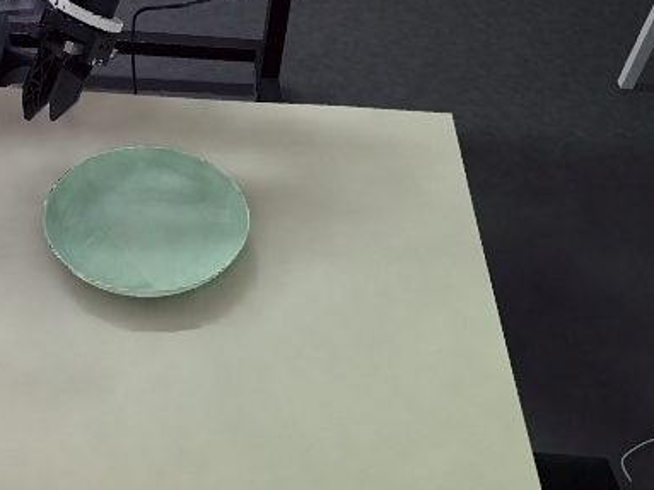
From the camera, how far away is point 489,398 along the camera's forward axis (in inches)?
35.82

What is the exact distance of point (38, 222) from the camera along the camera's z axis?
0.967 meters

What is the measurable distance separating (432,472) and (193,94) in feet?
5.244

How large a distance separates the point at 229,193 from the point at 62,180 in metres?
0.160

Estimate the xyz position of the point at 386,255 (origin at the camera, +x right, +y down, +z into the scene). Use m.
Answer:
(0.062, 0.011, 1.008)

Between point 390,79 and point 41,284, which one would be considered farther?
point 390,79

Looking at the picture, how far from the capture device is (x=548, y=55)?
2.644 metres

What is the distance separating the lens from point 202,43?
221.7cm

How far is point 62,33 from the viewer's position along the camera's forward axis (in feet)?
3.011

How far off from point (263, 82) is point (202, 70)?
0.260m

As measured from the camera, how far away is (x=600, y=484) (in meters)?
1.717

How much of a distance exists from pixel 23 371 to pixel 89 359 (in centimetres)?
5.4

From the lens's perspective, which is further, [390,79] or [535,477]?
[390,79]

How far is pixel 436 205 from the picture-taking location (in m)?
1.067

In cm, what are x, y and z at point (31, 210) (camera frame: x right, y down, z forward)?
(-28.4, -3.4, 97.5)

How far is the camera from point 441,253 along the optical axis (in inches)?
40.21

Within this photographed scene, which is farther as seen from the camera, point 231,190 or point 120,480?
point 231,190

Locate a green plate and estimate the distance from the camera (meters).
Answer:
(171,209), 0.997 meters
